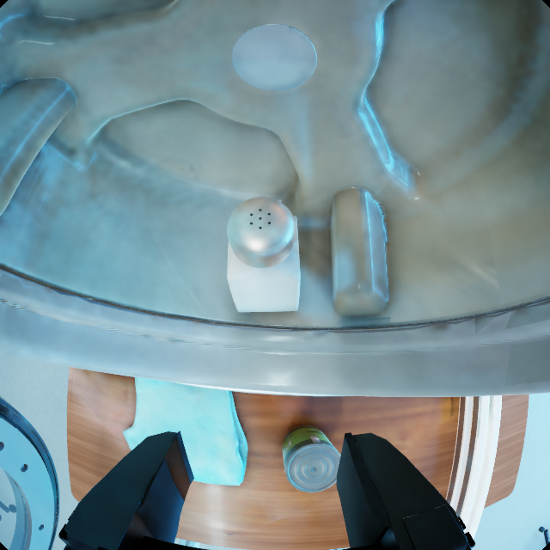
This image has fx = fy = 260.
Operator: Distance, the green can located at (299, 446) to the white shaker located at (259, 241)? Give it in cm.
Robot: 16.7cm
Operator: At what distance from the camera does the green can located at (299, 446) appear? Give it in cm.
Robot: 17.1cm
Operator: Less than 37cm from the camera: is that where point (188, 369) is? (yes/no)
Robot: yes
